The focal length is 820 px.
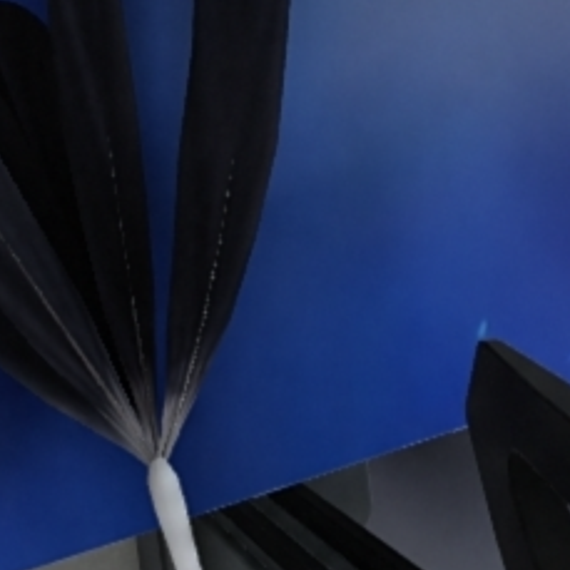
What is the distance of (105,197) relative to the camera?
176 millimetres

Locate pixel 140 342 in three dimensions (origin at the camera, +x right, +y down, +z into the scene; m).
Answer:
(-0.033, 0.012, 0.186)

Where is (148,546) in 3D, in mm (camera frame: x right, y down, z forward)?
(-138, 252, 850)

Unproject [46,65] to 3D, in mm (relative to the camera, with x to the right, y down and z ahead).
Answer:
(-54, -50, 177)

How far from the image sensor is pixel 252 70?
162mm

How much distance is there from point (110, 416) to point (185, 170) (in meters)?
0.057

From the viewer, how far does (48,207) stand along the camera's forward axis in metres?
0.171

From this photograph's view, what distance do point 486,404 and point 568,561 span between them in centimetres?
2.0

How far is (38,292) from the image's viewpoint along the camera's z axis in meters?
0.163

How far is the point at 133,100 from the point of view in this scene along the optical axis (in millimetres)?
182

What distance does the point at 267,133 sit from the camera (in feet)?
0.562

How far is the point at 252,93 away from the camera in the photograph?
0.164m

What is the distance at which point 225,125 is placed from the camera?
6.41 inches

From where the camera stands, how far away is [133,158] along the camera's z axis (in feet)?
0.596
